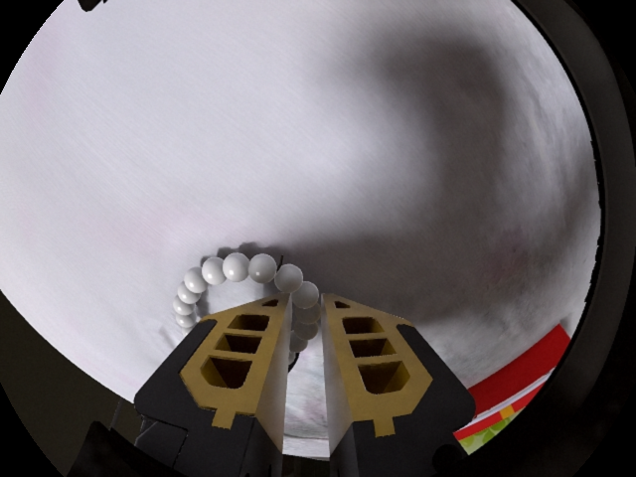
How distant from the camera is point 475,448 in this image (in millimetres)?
283

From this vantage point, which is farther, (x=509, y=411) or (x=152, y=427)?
(x=509, y=411)

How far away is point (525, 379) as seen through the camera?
0.130 meters

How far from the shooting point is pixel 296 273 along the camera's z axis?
7.9cm

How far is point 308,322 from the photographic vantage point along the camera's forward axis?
87 millimetres

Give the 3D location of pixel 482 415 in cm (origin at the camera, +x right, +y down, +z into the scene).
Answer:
(30.8, 33.2, 28.7)

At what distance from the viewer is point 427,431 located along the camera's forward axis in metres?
0.029

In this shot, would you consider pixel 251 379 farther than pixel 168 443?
Yes

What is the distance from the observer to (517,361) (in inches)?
5.81

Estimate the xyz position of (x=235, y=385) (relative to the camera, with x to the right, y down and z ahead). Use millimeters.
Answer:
(-24, 42, 57)

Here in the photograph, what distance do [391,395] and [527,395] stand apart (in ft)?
1.570

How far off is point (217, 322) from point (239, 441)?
4.2cm

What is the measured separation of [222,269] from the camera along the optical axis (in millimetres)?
78

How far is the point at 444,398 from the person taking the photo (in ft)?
0.115

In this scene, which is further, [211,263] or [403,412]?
[211,263]

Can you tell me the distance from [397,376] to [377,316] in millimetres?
24

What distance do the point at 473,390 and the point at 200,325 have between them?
24.6 centimetres

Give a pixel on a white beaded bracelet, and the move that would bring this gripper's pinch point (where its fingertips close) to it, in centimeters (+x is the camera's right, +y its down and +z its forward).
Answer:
(201,280), offset (-3.7, -1.1, -1.6)
